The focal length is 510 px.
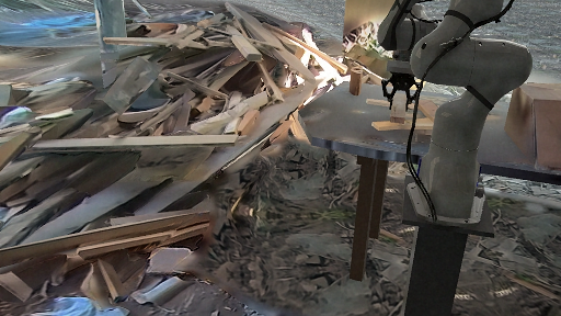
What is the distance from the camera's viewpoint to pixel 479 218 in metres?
1.168

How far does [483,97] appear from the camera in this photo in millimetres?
1120

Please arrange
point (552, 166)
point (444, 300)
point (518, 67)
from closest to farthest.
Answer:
1. point (518, 67)
2. point (444, 300)
3. point (552, 166)

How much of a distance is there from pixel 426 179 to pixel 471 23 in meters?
0.360

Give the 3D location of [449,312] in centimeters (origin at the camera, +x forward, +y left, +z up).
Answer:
(131.3, -43.2, -39.3)

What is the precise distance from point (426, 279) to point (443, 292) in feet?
0.179

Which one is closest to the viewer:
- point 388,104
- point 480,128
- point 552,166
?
point 480,128

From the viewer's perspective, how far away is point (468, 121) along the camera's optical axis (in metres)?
1.151

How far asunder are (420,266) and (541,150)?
0.518 metres

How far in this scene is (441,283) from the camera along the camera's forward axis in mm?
1285

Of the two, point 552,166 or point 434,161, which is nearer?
point 434,161

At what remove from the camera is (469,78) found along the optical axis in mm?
1116

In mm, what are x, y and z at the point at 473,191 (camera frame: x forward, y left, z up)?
(1166, -438, -76)

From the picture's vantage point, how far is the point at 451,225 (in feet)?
3.782

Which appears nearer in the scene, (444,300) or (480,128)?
(480,128)

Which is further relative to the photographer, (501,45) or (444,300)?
(444,300)

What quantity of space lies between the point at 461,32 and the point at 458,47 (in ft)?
0.113

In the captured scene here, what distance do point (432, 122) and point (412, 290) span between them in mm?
642

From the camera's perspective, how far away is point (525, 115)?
154.5 cm

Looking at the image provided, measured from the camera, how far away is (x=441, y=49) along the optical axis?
1.111 m

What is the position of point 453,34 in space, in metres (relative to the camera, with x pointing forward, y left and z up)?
(1.106, -0.371, 0.265)

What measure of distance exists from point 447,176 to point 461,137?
0.093m

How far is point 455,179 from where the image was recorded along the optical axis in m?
1.171
